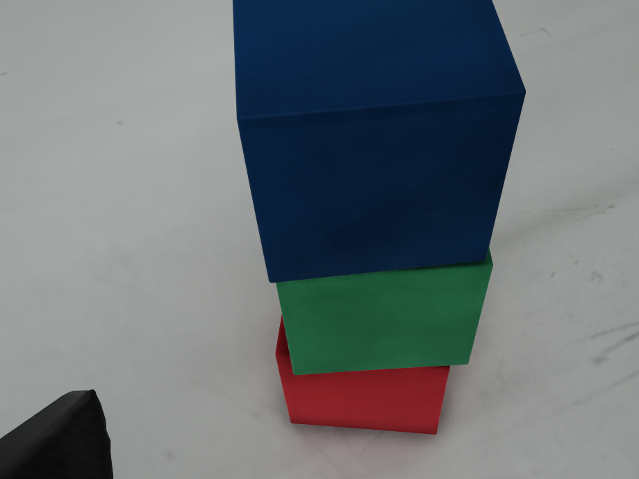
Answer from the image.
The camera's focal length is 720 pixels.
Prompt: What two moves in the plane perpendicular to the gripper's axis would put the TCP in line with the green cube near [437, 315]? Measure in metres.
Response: right by 0.017, then down by 0.010

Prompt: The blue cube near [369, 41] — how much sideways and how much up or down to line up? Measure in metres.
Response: left by 0.001, then up by 0.058

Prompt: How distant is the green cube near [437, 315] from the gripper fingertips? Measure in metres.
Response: 0.065

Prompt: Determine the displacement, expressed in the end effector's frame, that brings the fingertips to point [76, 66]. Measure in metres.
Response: left by 0.140, then up by 0.023, then forward by 0.270

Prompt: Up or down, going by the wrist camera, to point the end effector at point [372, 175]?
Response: up

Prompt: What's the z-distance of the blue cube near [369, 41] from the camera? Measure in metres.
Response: 0.131

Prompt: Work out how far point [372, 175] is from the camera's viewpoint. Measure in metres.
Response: 0.135

